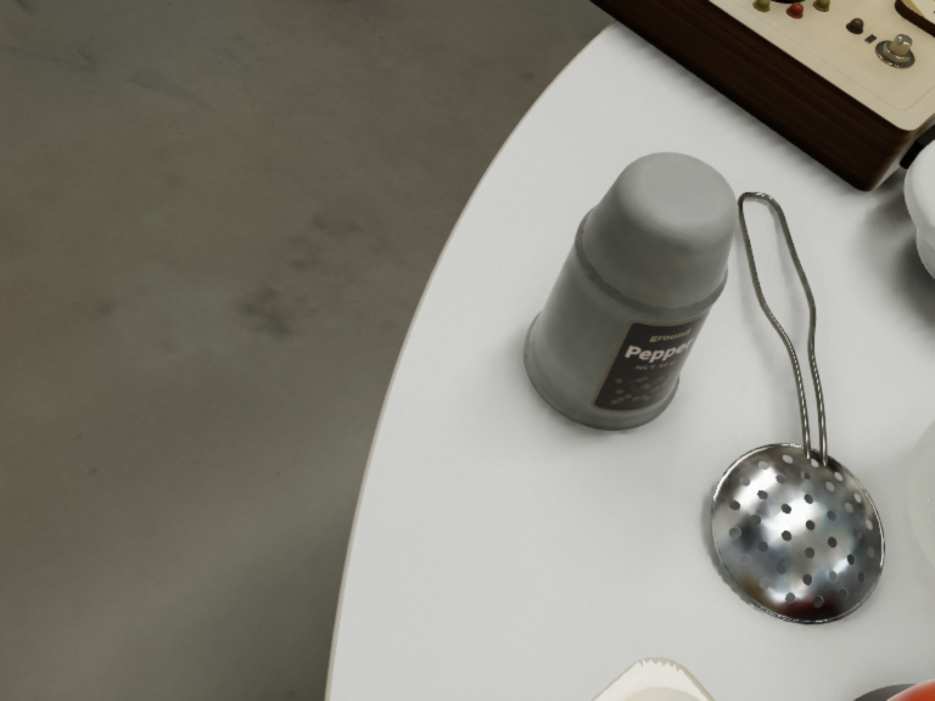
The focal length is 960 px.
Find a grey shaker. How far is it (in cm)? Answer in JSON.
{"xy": [666, 228], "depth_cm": 21.1}
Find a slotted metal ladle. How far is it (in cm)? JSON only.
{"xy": [729, 560], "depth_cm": 24.3}
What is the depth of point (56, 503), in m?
0.988
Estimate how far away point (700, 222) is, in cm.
21.2
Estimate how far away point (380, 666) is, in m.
0.220
